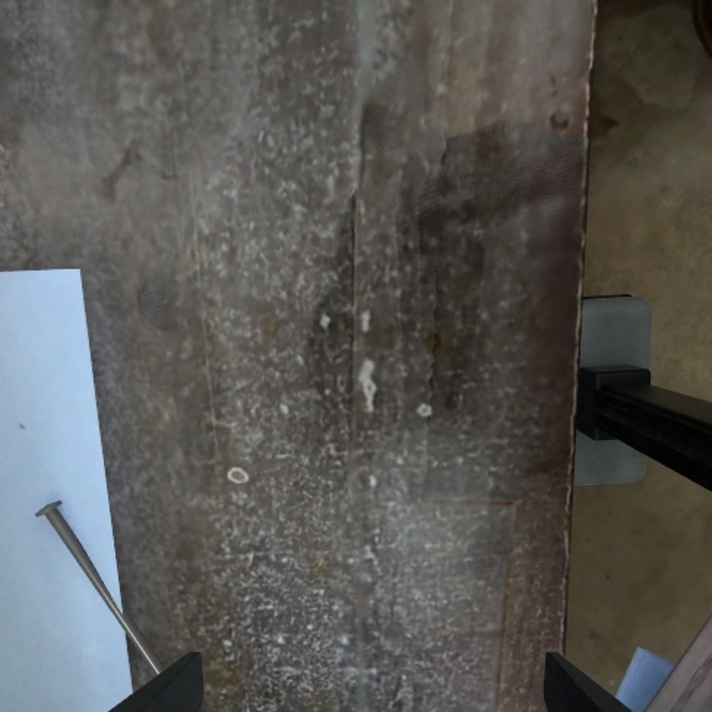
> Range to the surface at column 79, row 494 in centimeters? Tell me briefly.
Depth: 17.7 centimeters.
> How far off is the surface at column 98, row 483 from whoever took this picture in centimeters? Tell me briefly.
Its depth is about 17.4 centimeters.
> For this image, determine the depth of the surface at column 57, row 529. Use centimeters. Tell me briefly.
Its depth is about 17.6 centimeters.
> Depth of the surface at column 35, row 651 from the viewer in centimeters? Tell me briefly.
I'd say 19.2 centimeters.
